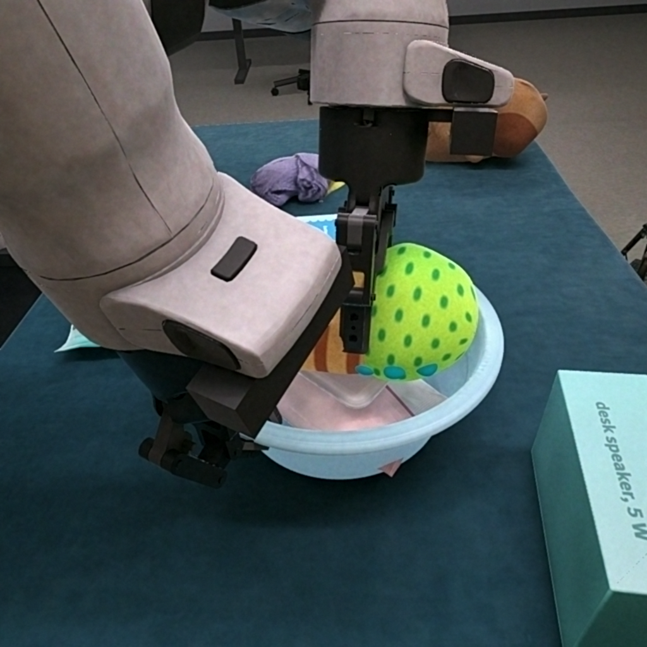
[request] Which is the far one, pixel (x=222, y=386) or pixel (x=60, y=40)?
(1) pixel (x=222, y=386)
(2) pixel (x=60, y=40)
[reply] 1
[request] If I drew a straight line from pixel (x=296, y=338) to pixel (x=60, y=40), how long would it be?
(1) 12 centimetres
(2) 7 centimetres
[reply] 1
[request] Which is closest to the camera between pixel (x=21, y=476) and pixel (x=296, y=338)?
(1) pixel (x=296, y=338)
(2) pixel (x=21, y=476)
[reply] 1
